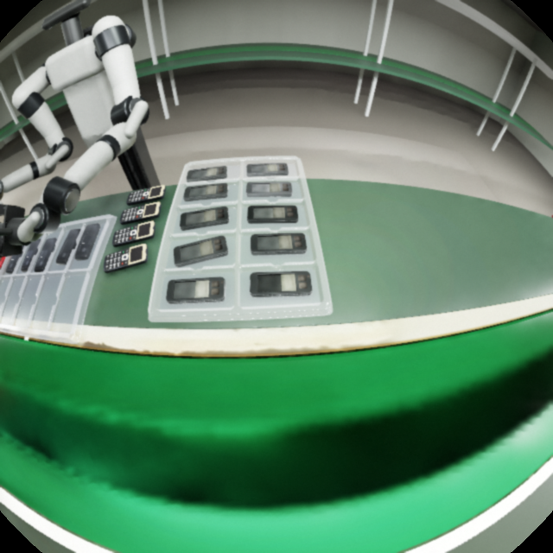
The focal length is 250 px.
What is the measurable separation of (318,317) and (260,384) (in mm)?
150

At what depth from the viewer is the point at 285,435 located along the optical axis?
329mm

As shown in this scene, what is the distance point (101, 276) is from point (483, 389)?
84.4cm

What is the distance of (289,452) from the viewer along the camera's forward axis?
0.315m

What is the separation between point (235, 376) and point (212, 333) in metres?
0.082

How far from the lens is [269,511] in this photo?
0.260 m

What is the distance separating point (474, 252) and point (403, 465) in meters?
0.540

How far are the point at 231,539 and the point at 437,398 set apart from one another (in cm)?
42.6

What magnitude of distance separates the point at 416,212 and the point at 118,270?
726 mm

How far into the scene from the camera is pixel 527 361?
365 millimetres

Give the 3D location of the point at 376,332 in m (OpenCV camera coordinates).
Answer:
(0.177, 0.099, 0.412)

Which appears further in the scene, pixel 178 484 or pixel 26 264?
pixel 26 264

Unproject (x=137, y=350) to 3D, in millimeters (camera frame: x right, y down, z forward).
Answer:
(-245, 131, 382)

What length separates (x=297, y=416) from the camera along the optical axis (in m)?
0.345

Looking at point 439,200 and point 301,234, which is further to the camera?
point 439,200

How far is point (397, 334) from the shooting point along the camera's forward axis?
40.9 cm

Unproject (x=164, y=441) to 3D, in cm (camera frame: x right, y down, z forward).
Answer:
(-17.9, 26.5, 31.1)

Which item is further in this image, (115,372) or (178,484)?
(115,372)

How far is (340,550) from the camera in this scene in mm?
215

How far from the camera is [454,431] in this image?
12.33 inches

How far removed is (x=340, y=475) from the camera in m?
0.292
